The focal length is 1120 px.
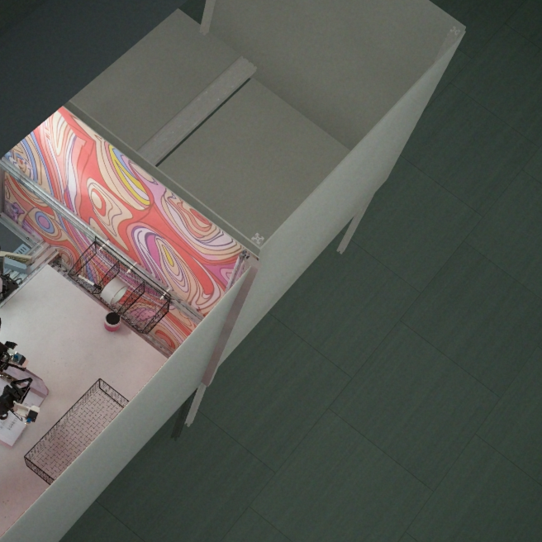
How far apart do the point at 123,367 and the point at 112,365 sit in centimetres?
4.0

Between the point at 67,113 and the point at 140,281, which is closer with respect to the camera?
the point at 67,113

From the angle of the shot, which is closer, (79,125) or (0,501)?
(79,125)

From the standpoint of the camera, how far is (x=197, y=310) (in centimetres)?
395.4

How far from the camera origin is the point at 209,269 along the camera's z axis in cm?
369.2

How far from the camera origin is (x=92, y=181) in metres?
3.781

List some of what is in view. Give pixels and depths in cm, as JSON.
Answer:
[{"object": "white hollow cylinder", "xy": [112, 293], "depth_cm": 395.1}]

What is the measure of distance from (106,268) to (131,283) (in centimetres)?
10.9

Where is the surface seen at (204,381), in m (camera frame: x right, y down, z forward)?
(-0.253, 0.418, 4.264)

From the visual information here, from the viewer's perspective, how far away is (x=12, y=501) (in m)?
3.889

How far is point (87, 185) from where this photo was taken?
382.9cm

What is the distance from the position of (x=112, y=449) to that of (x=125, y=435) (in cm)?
6.3

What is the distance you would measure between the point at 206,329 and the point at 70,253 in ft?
3.296

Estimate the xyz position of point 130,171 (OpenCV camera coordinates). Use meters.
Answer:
(-0.444, -0.316, 3.569)

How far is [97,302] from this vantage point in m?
4.323

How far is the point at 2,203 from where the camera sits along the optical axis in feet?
14.269

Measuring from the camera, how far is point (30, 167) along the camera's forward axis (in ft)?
13.165

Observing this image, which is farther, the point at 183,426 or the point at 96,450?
the point at 183,426
